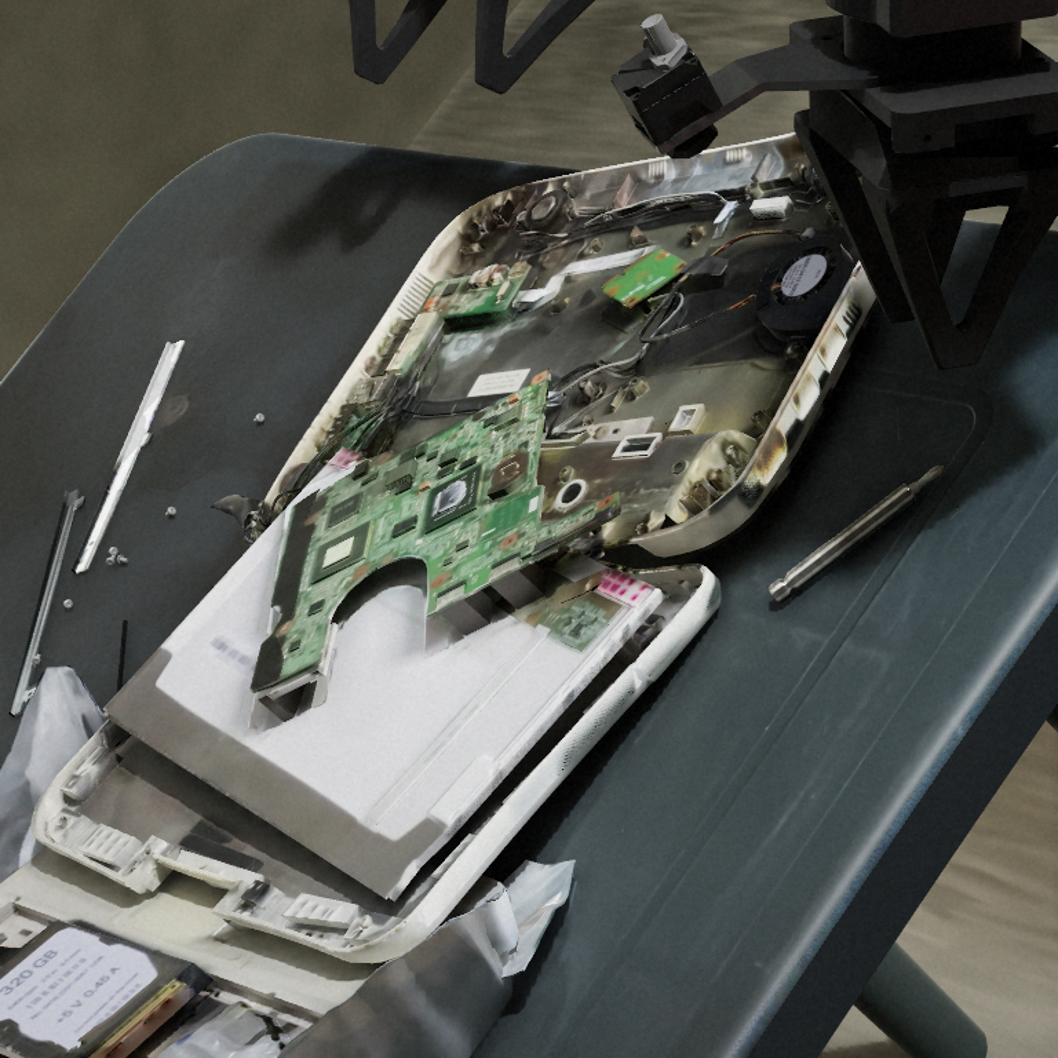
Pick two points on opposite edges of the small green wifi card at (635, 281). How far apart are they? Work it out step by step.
Real span ≈ 3.1 cm
Endpoints: (613, 298), (674, 255)
Span in the image = √((674 - 613)² + (298 - 255)²) = 75 px
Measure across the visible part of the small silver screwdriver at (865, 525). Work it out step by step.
Real span ≈ 7.5 cm
Endpoints: (774, 596), (943, 465)
Span in the image = √((943 - 774)² + (596 - 465)²) = 214 px
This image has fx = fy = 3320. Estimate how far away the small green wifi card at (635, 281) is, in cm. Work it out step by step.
Depth = focal length · real span / span in the image = 3320 · 3.1 / 75 = 137.2 cm
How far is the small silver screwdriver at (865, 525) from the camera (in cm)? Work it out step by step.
Depth = focal length · real span / span in the image = 3320 · 7.5 / 214 = 116.4 cm
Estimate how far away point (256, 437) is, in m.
1.492
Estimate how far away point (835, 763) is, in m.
1.099
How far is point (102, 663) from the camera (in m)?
1.451
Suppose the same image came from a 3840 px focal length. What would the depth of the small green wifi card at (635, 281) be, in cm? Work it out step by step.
Depth = focal length · real span / span in the image = 3840 · 3.1 / 75 = 158.7 cm
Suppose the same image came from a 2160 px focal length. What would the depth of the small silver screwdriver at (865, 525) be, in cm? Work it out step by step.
Depth = focal length · real span / span in the image = 2160 · 7.5 / 214 = 75.7 cm
